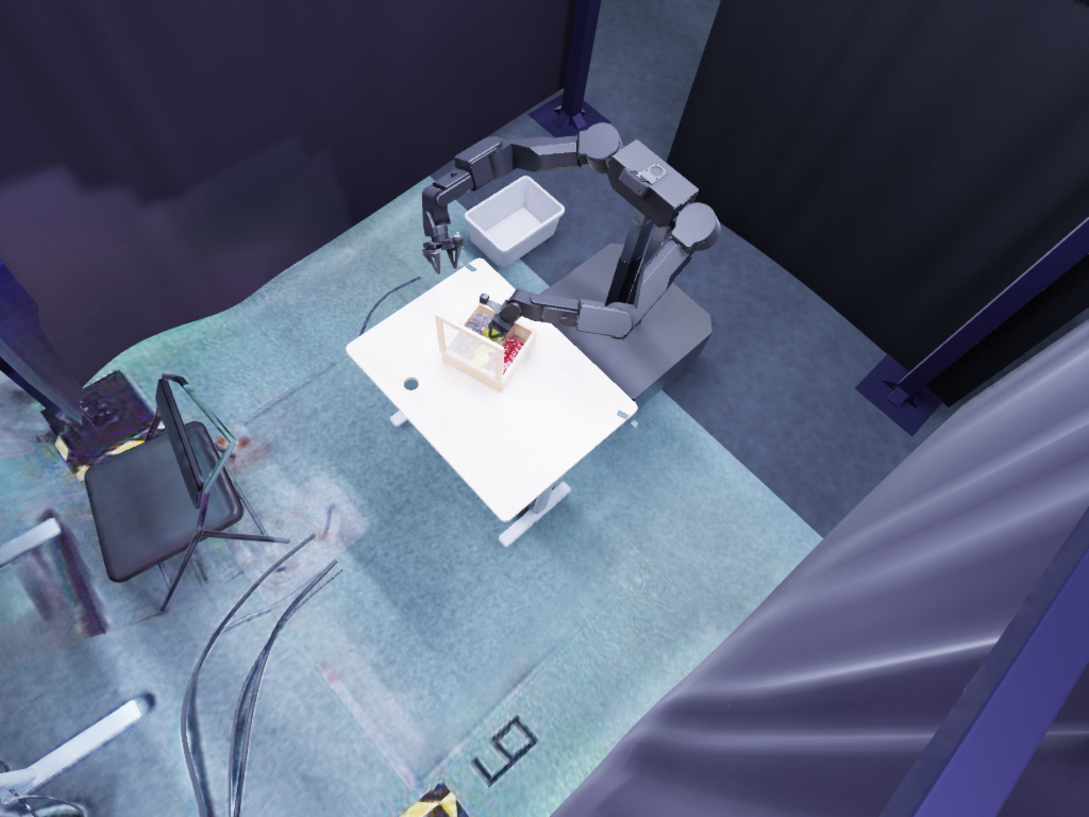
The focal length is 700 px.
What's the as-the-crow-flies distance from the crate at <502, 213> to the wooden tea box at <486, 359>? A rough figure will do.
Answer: 1.5 metres
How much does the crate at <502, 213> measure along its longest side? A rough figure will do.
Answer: 0.4 metres
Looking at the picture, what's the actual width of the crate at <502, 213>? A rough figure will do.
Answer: 0.3 metres
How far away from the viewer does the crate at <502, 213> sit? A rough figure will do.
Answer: 3.4 metres
